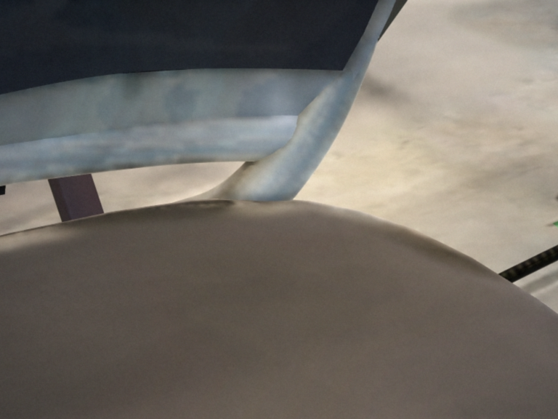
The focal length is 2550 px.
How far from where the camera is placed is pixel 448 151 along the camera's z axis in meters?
2.469

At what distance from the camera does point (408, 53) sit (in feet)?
8.788

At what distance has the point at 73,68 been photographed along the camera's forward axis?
4.479ft

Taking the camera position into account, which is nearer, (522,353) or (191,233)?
(522,353)

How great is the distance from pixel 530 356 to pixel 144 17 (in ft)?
0.912

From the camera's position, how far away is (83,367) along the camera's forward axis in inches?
48.86

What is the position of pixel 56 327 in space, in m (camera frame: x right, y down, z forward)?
(-0.112, 0.059, 1.278)

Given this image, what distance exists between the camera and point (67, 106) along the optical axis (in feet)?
4.548

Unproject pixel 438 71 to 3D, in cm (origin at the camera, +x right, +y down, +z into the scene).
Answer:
(16.5, -14.3, 263.6)

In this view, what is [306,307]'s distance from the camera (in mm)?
1298

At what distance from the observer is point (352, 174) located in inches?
95.57

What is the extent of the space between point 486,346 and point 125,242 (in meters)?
0.218

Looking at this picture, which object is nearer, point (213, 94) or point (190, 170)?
point (213, 94)

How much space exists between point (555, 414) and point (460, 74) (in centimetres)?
144.0

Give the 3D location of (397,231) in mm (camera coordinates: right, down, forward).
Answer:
(65, 12, 1395)

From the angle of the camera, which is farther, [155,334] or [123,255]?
[123,255]

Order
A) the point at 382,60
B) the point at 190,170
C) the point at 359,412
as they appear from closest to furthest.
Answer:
the point at 359,412
the point at 190,170
the point at 382,60

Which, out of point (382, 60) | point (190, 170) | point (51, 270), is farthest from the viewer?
point (382, 60)

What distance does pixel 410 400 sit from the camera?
1.216 m

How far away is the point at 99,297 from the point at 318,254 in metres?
0.124

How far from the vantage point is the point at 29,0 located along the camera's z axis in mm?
1311

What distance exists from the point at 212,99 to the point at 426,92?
1203 mm

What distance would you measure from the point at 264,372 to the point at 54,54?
0.227 meters
